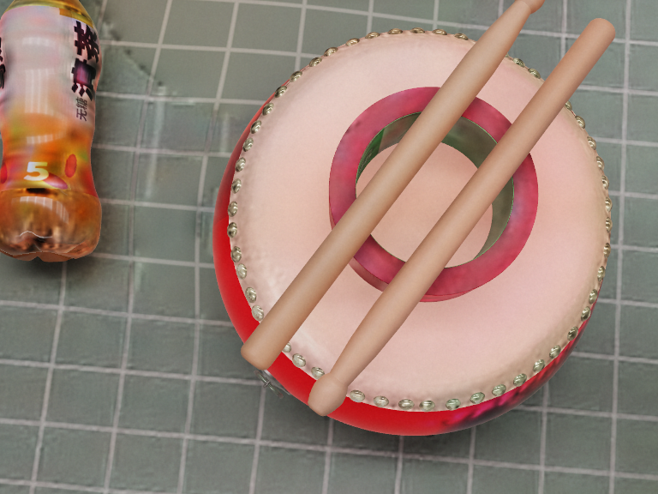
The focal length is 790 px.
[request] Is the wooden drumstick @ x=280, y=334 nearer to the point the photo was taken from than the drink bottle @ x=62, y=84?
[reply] yes
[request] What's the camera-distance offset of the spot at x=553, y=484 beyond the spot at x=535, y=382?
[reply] 8.9 centimetres
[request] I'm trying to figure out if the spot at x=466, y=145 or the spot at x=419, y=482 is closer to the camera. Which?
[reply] the spot at x=466, y=145
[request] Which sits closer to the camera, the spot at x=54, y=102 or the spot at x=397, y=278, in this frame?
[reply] the spot at x=397, y=278
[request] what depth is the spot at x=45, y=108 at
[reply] 51.2 centimetres
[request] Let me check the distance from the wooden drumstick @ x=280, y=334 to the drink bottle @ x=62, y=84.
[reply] 26.7 centimetres
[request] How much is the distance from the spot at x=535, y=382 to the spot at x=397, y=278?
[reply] 12.9 centimetres
